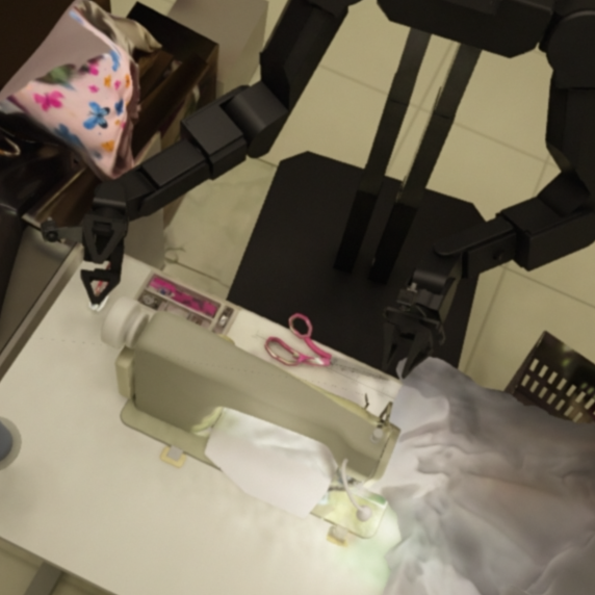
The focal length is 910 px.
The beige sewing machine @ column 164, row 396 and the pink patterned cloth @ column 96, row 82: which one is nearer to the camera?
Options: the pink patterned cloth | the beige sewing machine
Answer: the beige sewing machine
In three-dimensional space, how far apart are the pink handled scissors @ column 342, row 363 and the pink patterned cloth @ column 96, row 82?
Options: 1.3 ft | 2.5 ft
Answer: 2.5 ft
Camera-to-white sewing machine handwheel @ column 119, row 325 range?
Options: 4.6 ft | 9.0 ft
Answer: 4.6 ft
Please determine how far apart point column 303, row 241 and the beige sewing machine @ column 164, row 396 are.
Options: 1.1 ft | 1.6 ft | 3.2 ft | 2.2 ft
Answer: 3.2 ft
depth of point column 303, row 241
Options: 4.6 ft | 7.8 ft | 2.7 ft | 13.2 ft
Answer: 7.8 ft
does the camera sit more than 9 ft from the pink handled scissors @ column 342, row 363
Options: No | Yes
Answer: No
